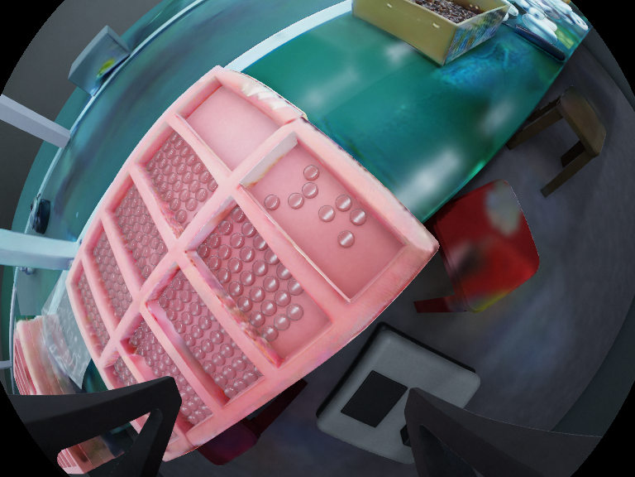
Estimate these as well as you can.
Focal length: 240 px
The depth of the grey box at column 110, row 63 is 304 millimetres.
In this photo, of the red stool at column 508, row 257 and the pink plastic tray at column 190, row 227, the one closer to the camera is the pink plastic tray.
Seen from the camera, the surface at column 279, row 155 lies at a depth of 207 millimetres.
As the crow flies, the pink plastic tray at column 190, row 227 to the red stool at column 508, row 257 is 653 millimetres.
The surface at column 470, row 98 sits 200 millimetres from the camera.
As far as I can tell, the surface at column 453, row 7 is 202 millimetres from the camera.
Along the camera's viewing axis, the surface at column 284, row 163 is 213 millimetres out.
The surface at column 228, row 4 sits 305 millimetres from the camera.
